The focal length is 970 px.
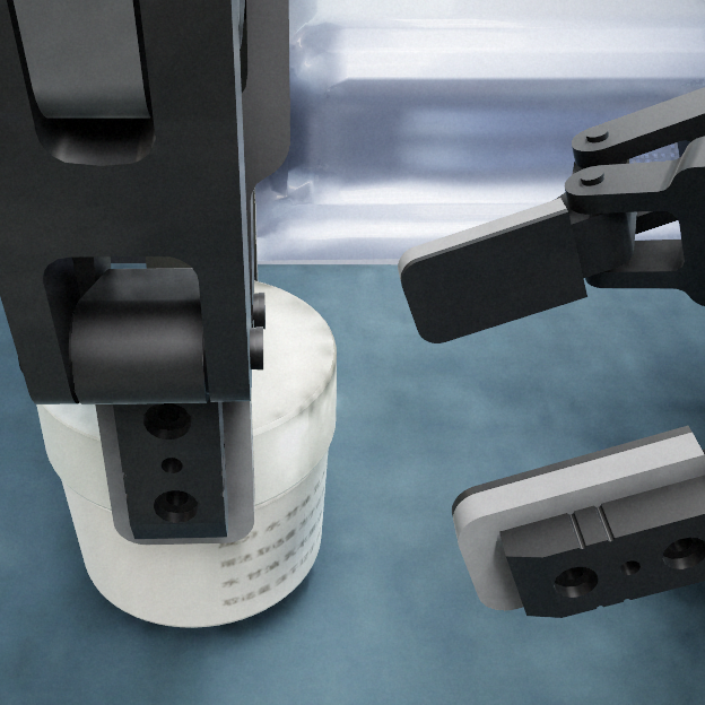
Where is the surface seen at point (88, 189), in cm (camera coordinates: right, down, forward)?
(-2.4, -1.5, 8.7)

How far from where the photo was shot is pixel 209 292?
9.6 centimetres

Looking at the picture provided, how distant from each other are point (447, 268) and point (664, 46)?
0.28m

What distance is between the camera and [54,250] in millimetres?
91

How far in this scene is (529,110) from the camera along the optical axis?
435 millimetres

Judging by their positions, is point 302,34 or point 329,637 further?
point 302,34

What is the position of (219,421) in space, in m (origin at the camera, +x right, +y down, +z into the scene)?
(-0.018, 0.010, 0.133)

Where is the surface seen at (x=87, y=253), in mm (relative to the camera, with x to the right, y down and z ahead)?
(-25, -9, 92)

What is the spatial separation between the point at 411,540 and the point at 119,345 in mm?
121

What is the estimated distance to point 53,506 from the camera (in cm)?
21.7

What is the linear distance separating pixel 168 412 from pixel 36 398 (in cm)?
3.1

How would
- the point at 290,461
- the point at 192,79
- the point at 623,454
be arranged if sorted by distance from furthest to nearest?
the point at 290,461, the point at 623,454, the point at 192,79

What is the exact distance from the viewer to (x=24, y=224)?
89 millimetres

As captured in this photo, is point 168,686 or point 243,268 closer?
point 243,268

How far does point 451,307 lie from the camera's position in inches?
8.41

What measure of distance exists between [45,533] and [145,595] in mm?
45

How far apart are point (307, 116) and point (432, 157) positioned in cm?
5.9

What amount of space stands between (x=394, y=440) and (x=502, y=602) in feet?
0.29

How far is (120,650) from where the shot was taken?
0.608 ft

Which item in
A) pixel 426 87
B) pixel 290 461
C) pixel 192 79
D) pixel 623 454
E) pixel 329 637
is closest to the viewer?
pixel 192 79

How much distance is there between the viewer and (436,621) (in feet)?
0.64

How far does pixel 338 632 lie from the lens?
19.1 centimetres
